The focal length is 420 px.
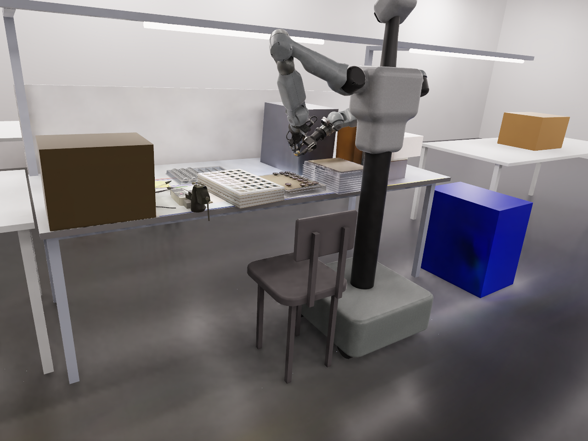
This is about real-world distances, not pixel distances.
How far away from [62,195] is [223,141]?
134.4cm

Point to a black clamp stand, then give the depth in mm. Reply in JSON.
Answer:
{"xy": [196, 196], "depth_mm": 1791}

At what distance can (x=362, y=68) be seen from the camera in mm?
1870

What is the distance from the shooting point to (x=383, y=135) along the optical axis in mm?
1942

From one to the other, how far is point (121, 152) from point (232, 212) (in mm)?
603

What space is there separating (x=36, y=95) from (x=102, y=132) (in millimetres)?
345

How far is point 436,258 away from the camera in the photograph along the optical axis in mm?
3010

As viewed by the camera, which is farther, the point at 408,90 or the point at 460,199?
the point at 460,199

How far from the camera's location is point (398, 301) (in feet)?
7.067

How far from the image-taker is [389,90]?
6.037 ft

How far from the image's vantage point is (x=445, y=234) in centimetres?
291.9

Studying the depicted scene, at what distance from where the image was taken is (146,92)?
238.0cm

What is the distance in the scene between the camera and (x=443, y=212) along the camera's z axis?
2.907m

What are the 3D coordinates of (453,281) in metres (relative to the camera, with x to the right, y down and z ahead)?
(1.103, 0.425, 2.922)

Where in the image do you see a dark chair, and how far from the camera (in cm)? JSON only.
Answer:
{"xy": [295, 286], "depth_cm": 183.1}

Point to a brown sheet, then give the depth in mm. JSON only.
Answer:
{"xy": [333, 163], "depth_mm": 2368}

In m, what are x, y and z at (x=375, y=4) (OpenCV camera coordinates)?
(0.367, -0.965, 1.886)

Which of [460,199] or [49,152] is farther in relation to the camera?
[460,199]

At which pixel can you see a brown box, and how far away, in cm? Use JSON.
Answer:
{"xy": [87, 186], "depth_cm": 154.3}

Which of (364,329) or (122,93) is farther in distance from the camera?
(122,93)

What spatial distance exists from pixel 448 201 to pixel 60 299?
235.1 cm
